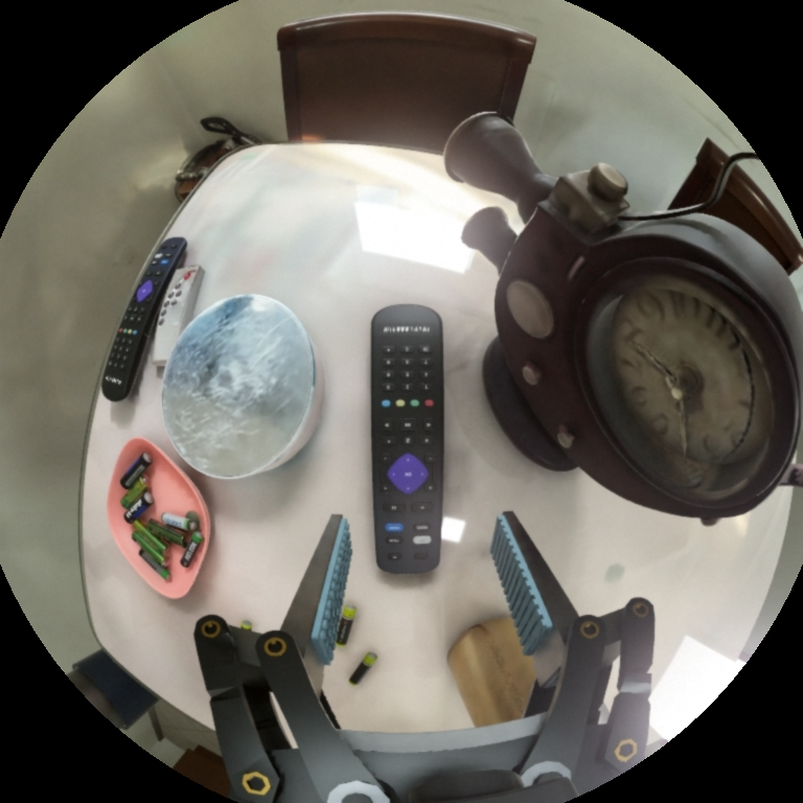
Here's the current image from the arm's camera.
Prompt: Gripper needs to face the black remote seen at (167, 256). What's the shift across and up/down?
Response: left 10.7 inches; up 7.2 inches

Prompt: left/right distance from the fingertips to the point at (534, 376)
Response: right 2.5 inches

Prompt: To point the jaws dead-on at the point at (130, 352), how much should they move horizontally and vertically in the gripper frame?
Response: left 11.3 inches; up 3.2 inches

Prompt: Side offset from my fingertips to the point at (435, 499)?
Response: right 0.5 inches

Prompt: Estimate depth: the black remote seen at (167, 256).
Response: 9.2 inches

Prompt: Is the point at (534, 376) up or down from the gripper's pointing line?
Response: up

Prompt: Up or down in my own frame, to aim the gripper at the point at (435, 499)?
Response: down

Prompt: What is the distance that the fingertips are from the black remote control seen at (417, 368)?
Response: 4.5 inches

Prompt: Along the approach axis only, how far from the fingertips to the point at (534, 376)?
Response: 1.8 inches

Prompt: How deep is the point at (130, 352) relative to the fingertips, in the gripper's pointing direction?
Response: 4.4 inches

